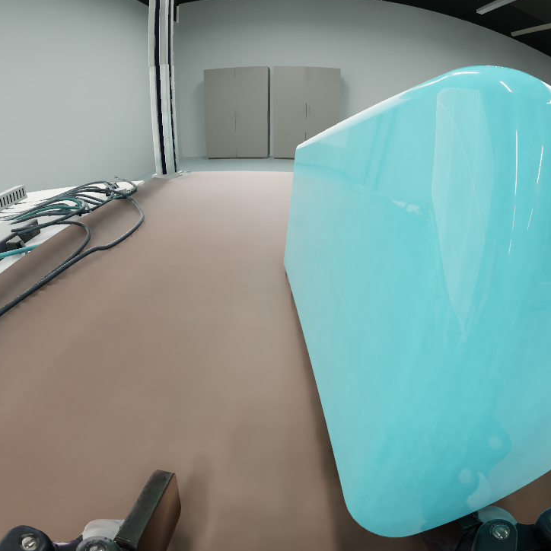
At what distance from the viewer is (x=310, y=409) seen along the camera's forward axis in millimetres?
139

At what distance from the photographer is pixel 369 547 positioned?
0.077 meters

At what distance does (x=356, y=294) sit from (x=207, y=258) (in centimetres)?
21.8

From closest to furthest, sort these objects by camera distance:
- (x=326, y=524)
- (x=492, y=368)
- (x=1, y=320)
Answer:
1. (x=492, y=368)
2. (x=326, y=524)
3. (x=1, y=320)

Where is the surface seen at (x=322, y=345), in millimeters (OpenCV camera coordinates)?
(18, 27, 111)

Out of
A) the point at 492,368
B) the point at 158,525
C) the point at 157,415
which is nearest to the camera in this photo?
the point at 492,368

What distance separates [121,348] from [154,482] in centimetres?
11.5

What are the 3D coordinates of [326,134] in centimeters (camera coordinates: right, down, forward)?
(2.3, -6.2, 11.9)

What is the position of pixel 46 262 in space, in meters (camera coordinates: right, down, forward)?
(-0.260, -0.014, 0.269)

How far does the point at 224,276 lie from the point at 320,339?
0.149 meters

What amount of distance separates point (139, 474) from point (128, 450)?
0.046 ft

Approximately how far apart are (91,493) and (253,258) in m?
0.228

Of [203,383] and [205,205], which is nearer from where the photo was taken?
[203,383]

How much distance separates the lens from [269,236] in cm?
32.2

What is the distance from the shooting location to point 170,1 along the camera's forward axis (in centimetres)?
40.6

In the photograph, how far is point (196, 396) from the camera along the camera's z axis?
144 mm

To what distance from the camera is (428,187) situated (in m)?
0.044

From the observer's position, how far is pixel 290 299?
22.2cm

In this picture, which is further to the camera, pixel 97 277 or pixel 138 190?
pixel 138 190

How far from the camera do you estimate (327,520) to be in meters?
0.090

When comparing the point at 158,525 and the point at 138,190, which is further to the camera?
the point at 138,190

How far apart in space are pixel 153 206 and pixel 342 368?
1.372 feet

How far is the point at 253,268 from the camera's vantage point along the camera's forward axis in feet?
0.859
